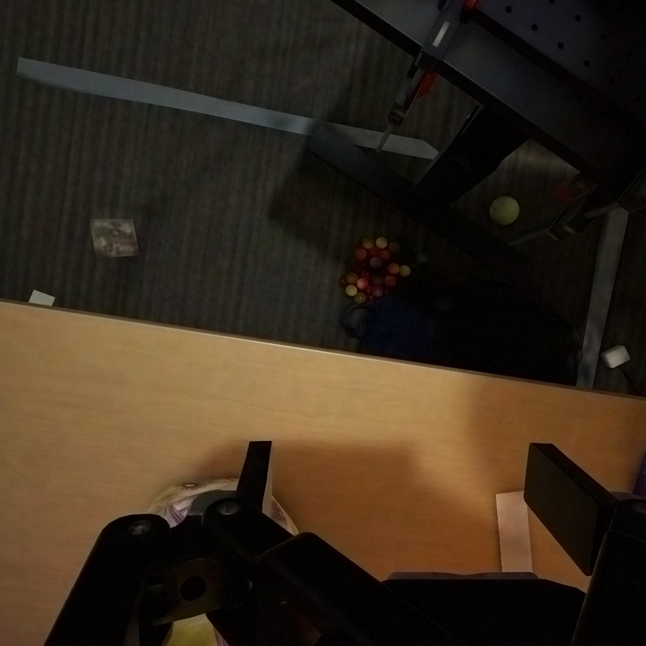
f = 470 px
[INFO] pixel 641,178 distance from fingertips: 34.6 centimeters
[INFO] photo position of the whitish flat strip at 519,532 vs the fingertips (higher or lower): lower
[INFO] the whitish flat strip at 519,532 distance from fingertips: 32.8 centimeters
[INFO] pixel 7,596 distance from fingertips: 43.6 centimeters
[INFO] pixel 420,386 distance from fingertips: 25.3 centimeters
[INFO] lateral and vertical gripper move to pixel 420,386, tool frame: right: 7.0 centimeters, then down: 5.6 centimeters
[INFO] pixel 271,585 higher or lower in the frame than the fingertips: lower
